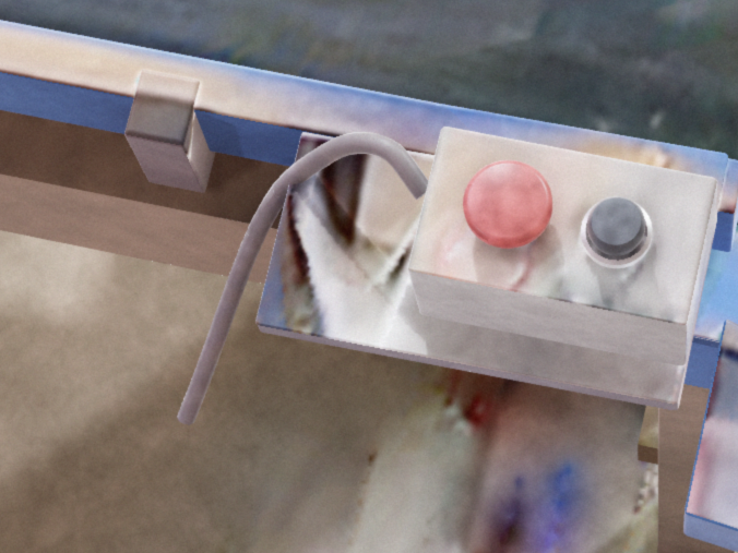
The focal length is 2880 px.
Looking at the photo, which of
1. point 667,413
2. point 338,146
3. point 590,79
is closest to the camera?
point 338,146

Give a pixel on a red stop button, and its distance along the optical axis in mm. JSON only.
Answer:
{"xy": [504, 191], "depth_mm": 1252}

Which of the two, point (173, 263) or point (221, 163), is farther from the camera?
point (173, 263)

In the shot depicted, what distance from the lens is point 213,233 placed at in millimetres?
1466

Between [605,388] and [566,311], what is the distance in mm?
61

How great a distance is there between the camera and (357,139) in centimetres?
131.9

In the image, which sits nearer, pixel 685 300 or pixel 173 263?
pixel 685 300

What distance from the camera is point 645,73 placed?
1.420m

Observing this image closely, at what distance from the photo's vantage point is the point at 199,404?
1.486 m

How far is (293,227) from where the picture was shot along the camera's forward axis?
4.443 ft

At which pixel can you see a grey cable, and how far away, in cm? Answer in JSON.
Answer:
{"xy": [378, 143], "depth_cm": 131.1}

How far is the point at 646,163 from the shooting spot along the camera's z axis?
1.344 meters

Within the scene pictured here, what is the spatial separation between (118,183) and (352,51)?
134 millimetres

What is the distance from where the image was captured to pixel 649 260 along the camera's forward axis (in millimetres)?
1258

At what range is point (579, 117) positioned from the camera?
4.648ft

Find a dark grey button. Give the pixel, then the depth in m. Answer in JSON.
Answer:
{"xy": [618, 228], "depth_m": 1.242}

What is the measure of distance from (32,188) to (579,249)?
1.093ft

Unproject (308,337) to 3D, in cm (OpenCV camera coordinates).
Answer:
(-2.8, 2.8, 134.3)

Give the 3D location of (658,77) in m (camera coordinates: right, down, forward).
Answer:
(0.142, -0.098, 1.419)

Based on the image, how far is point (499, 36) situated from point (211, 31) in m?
0.145
